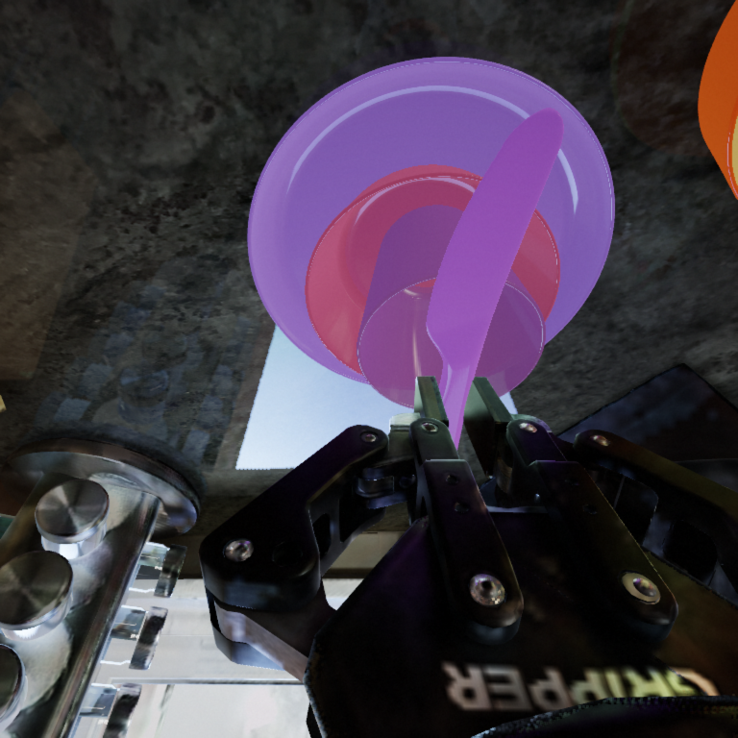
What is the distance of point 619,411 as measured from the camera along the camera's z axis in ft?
1.080

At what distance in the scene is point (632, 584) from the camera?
6.9 centimetres

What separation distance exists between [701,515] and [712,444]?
33.5cm

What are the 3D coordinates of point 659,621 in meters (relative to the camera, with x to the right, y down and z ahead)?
(0.045, 0.039, 0.064)

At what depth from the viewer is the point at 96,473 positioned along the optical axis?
373 mm

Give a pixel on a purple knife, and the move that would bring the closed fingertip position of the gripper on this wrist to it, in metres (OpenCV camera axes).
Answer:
[479, 240], offset (0.000, -0.050, -0.047)

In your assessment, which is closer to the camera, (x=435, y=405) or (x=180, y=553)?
(x=435, y=405)

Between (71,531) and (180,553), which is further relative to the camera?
(180,553)

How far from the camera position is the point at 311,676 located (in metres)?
0.064

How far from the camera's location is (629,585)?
0.227 feet

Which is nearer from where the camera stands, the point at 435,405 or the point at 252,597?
the point at 252,597

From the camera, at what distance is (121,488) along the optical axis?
0.384 meters

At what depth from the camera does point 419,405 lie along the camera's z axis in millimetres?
149

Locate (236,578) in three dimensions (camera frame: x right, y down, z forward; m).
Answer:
(-0.024, 0.038, 0.075)

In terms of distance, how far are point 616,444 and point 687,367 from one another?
23.8 cm

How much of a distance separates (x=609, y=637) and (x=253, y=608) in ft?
0.204

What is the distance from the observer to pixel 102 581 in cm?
33.2

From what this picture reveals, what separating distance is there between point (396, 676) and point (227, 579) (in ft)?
0.111
